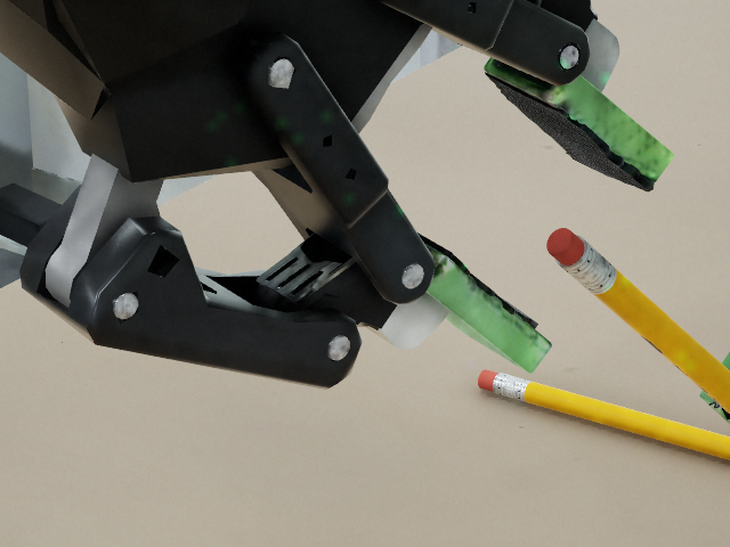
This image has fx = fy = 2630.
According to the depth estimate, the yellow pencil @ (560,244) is 52.7cm from the camera.
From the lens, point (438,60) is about 117.2cm away.
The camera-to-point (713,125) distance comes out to 110.0cm.
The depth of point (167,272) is 45.5cm.
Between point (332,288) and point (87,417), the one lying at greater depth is point (87,417).
